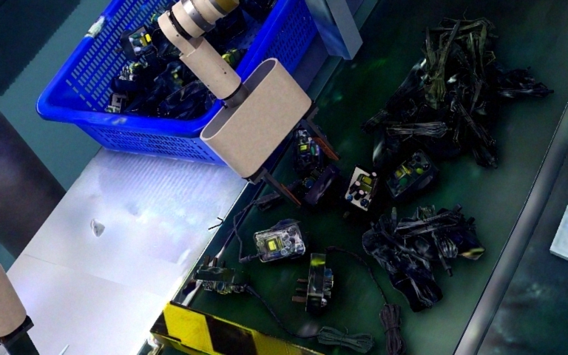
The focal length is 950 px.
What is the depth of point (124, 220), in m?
1.547
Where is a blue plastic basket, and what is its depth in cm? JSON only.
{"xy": [59, 101], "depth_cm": 161.9}
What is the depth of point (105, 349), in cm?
137.9
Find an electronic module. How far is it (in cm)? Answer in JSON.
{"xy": [291, 230], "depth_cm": 133.7}
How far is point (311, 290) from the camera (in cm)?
125.5
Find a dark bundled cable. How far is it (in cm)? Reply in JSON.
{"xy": [392, 310], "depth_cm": 122.1}
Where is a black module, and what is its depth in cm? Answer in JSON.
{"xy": [310, 200], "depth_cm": 137.7}
